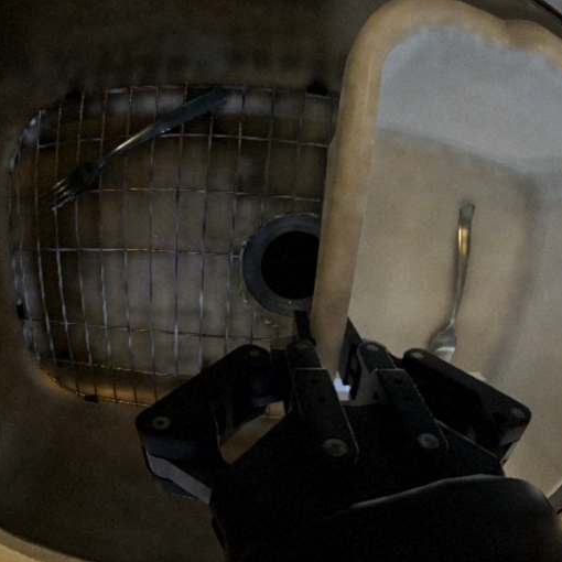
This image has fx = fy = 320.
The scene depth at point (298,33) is seven inches.
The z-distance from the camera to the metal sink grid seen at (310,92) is ten inches.
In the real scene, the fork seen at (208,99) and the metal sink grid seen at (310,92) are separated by four inches, point to point.
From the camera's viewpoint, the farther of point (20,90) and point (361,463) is point (20,90).
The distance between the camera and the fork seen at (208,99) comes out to ten inches.
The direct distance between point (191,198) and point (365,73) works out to ten inches.
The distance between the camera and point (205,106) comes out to ten inches.
